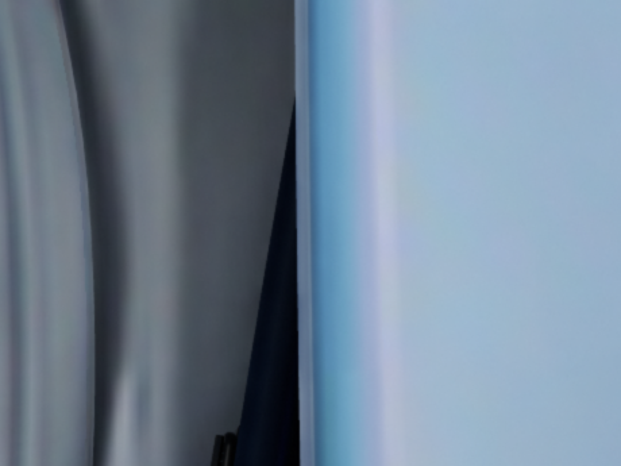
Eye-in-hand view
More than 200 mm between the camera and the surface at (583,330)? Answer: no
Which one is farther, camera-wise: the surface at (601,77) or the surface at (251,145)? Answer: Farther: the surface at (251,145)
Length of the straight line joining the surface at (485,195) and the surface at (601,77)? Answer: Best guess: 15 mm.
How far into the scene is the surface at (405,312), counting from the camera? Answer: The camera is 116 mm from the surface at (405,312).
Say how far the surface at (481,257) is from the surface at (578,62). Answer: About 19 mm.
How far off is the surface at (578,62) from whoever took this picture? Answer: It's 124 mm away.
